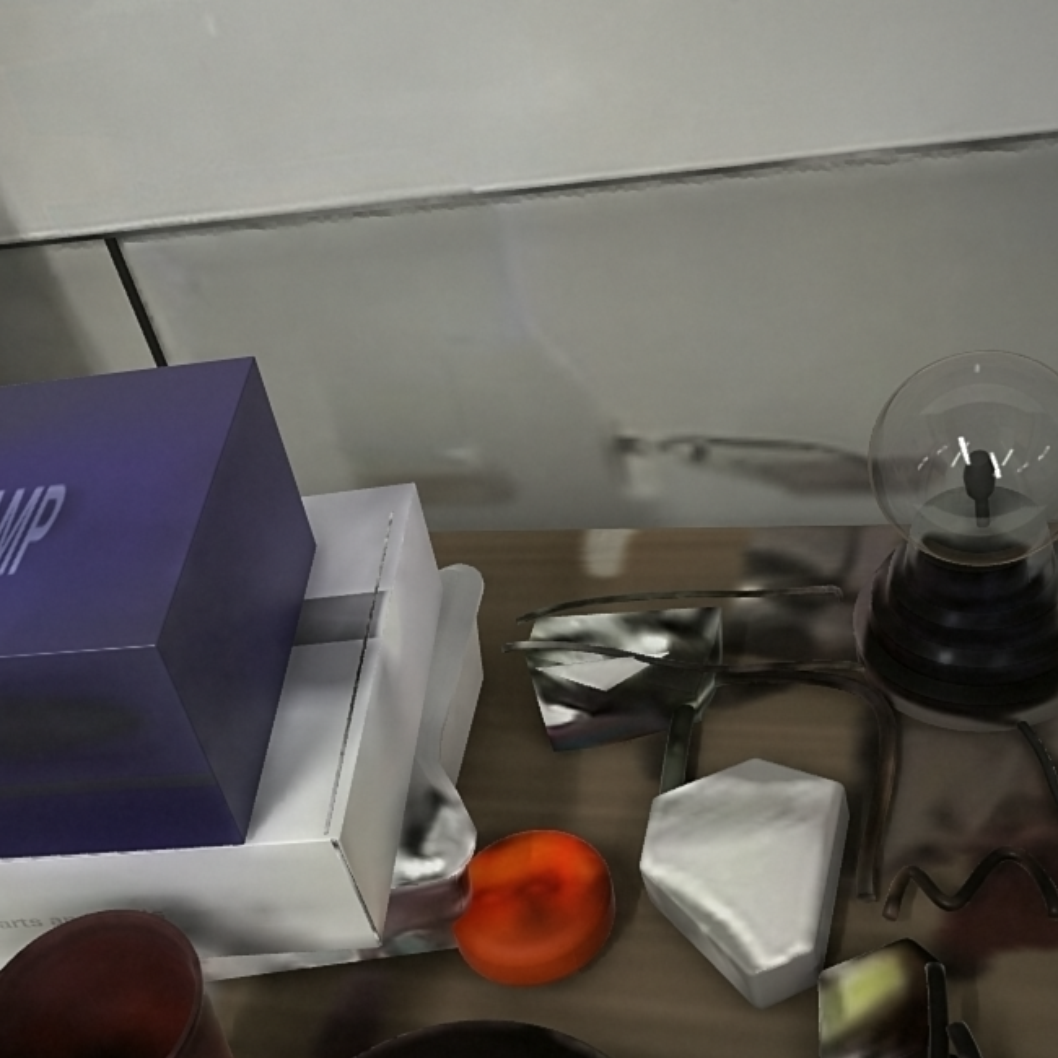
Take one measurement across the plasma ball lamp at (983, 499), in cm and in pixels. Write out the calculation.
Real size ~ 17.7 cm
Endpoints: (983, 349), (983, 732)
Size in the image = 732 - 349 = 383 px
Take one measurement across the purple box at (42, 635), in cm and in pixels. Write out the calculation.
Real size ~ 20.3 cm
Endpoints: (28, 382), (55, 855)
Size in the image = sqrt((55 - 28)**2 + (855 - 382)**2) = 474 px
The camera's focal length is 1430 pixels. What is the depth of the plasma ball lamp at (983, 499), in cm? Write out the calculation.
Depth = focal length * real size / size in the image = 1430 * 17.7 / 383 = 66.1 cm
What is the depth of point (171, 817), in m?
0.528
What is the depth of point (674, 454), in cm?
89.5
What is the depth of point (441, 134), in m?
0.779
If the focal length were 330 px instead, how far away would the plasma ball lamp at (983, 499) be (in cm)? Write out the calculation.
Depth = focal length * real size / size in the image = 330 * 17.7 / 383 = 15.3 cm
